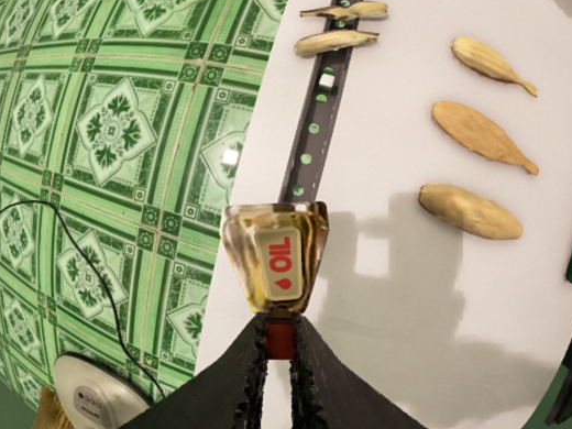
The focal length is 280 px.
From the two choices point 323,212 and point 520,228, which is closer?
point 323,212

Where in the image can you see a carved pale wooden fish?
[488,66]

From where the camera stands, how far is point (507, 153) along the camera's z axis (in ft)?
0.52

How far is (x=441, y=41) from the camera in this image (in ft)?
0.52

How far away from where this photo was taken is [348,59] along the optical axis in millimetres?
166

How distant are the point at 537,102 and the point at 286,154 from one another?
219mm

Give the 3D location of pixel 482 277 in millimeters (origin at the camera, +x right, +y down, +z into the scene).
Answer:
(150, 48, 175)

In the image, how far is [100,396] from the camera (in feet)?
1.43

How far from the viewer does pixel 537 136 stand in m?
0.16

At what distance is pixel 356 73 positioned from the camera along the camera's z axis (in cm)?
16.7

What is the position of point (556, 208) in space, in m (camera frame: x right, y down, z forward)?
(0.234, -0.006, 0.164)

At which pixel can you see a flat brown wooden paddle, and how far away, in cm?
(495,149), 15.7 cm

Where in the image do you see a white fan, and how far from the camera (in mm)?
(90, 409), 429 mm

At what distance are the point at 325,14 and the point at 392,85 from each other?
0.221 ft

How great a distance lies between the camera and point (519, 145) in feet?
0.53

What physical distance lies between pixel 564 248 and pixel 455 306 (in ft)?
0.44

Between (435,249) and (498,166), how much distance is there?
0.268ft

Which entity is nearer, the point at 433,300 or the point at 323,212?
the point at 323,212

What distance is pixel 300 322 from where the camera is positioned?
0.269 feet
